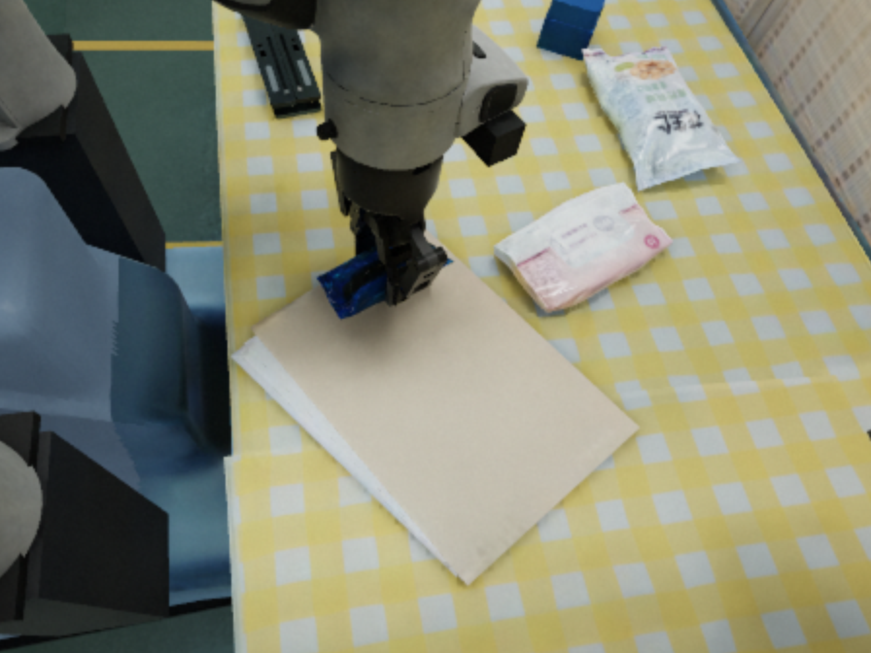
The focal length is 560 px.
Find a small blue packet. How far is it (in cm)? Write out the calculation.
Pixel: (356, 296)
Edges: (346, 260), (369, 306)
Apparent size = sqrt((369 - 346)**2 + (306 - 260)**2) = 51 px
Physical size ~ 4.8 cm
Depth = focal length * physical size / apparent size = 560 * 4.8 / 51 = 52.7 cm
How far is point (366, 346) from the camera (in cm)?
52.3
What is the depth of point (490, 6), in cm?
75.1
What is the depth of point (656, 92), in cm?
63.5
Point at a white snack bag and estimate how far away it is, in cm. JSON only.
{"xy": [650, 135], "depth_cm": 62.1}
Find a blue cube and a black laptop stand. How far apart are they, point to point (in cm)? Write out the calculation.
Blue cube: at (578, 10), depth ~ 66.5 cm
Black laptop stand: at (286, 98), depth ~ 63.2 cm
Difference across the image ~ 36.4 cm
Depth difference = 66.5 - 63.2 = 3.3 cm
Distance = sqrt(difference across the image**2 + depth difference**2) = sqrt(36.4**2 + 3.3**2) = 36.5 cm
